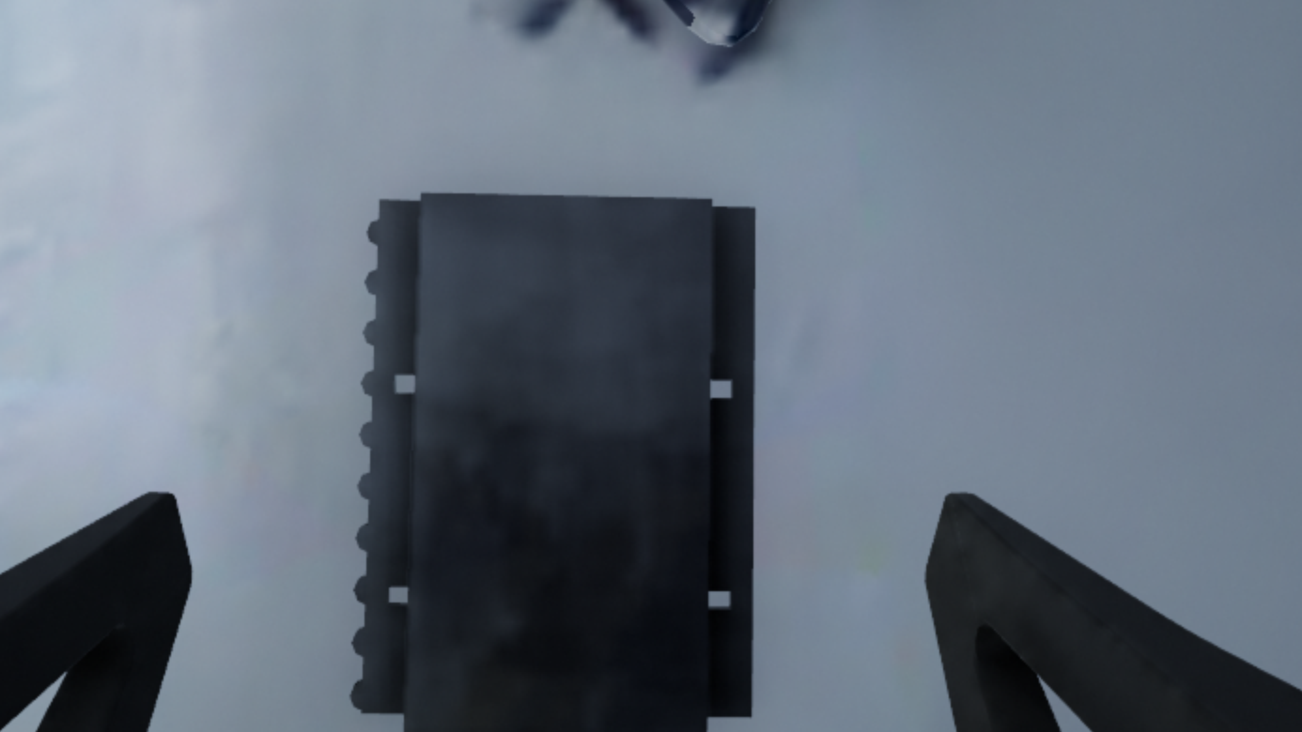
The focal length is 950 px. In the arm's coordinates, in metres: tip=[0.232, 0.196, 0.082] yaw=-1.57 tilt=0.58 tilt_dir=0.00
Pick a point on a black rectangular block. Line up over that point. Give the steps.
Black rectangular block: at (542, 565)
Where the gripper would land: (568, 479)
Gap right in the picture ≈ -0.004 m
Gap up in the picture ≈ -0.015 m
Picture right, in the arm's axes = (cos(yaw), sin(yaw)) = (cos(-1.57), sin(-1.57)) = (0.001, -1.000)
Picture up, in the arm's axes = (-sin(yaw), cos(yaw)) = (1.000, 0.001)
Move = gap right × picture right + gap up × picture up = -0.004 × (0.001, -1.000) + (-0.015) × (1.000, 0.001) = (-0.015, 0.004) m
Target = tip + move = (0.232, 0.196) + (-0.015, 0.004) = (0.217, 0.200) m
Length of the move = √((-0.015)² + 0.004²) = 0.016 m
Lined up to begin with (within 0.02 m)? 0.016 < 0.02, so yes
